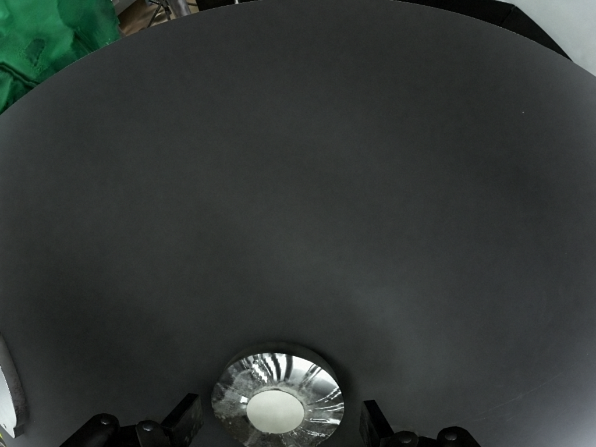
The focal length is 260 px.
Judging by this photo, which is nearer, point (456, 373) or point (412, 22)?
point (456, 373)

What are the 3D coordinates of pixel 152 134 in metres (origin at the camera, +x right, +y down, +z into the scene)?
(-0.100, -0.061, 0.152)

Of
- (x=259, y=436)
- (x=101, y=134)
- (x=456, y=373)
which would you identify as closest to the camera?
(x=259, y=436)

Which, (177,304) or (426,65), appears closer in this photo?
(177,304)

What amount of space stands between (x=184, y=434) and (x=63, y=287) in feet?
0.487

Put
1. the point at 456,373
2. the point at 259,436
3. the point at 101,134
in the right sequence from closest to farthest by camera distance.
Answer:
the point at 259,436
the point at 456,373
the point at 101,134

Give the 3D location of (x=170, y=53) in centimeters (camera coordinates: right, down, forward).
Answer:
(-10.4, -13.9, 16.2)

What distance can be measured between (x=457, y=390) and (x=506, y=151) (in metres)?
0.181

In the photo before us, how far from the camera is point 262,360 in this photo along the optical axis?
0.116m

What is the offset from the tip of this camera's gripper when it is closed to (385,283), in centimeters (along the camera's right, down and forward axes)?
(6.0, -7.0, 1.6)

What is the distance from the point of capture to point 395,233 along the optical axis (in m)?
0.143

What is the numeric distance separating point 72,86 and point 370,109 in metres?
0.280

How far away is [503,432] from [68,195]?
0.417 m

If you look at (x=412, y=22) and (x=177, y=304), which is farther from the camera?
(x=412, y=22)

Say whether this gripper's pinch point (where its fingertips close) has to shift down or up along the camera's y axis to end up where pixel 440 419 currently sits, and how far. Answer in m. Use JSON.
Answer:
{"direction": "down", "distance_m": 0.035}

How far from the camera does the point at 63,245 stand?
142 mm

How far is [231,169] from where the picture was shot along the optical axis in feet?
0.486

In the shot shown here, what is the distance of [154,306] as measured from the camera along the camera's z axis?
0.451ft

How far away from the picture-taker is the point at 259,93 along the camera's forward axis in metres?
0.155

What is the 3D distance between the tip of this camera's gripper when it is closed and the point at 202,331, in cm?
6.3

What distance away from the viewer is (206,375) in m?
0.132

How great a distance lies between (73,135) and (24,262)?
127mm

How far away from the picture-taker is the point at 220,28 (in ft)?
0.541

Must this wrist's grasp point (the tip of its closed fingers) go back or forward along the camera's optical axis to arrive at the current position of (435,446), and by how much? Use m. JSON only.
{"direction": "back", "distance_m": 0.059}

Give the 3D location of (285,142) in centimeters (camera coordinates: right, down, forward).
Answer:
(-0.8, -4.9, 15.0)

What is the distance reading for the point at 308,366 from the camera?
4.54 inches

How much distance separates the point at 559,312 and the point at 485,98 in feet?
0.648
